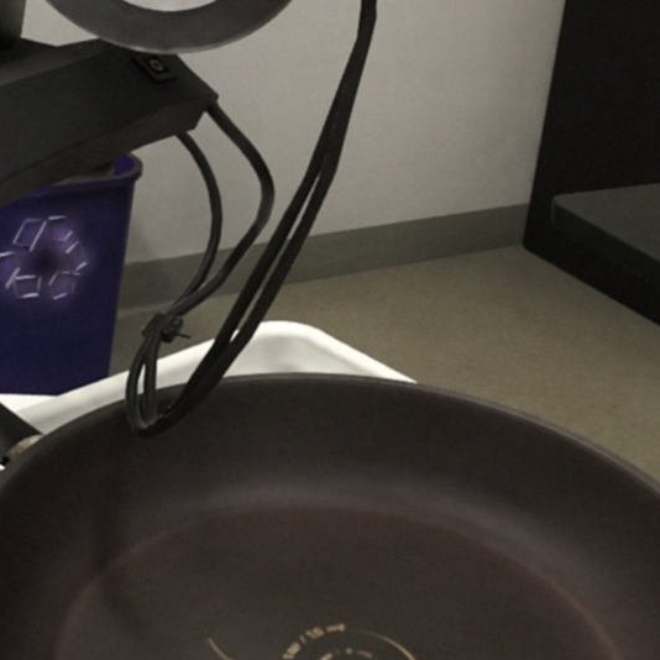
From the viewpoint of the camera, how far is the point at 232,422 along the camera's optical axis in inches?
25.42

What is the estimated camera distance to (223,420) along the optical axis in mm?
643

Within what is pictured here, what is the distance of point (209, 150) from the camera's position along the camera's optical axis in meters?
2.455

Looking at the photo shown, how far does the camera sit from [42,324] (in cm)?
207.3

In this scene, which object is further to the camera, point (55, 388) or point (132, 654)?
point (55, 388)

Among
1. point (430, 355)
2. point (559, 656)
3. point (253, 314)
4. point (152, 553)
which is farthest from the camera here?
point (430, 355)

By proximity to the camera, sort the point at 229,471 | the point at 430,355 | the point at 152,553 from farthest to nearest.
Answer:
the point at 430,355 > the point at 229,471 > the point at 152,553

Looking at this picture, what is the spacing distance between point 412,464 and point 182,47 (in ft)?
0.962

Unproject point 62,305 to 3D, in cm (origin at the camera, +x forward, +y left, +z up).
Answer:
(207.5, 41.5, 3.7)

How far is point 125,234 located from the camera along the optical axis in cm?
208.8

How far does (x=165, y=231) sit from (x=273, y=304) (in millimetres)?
257

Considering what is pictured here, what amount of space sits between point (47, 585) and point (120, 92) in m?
0.206

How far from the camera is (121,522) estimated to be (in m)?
0.605

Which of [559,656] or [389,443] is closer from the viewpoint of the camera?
[559,656]

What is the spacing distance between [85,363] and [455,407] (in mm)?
1575

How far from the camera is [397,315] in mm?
2582

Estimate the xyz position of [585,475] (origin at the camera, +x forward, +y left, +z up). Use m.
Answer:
(0.620, -0.118, -0.067)

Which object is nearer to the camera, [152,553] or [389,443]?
[152,553]

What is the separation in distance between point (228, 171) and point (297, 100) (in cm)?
18.6

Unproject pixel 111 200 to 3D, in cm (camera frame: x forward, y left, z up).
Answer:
(202.7, 33.0, 19.5)

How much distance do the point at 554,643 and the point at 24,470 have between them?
0.236 m

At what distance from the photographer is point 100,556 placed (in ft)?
1.928

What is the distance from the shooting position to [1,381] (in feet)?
6.841
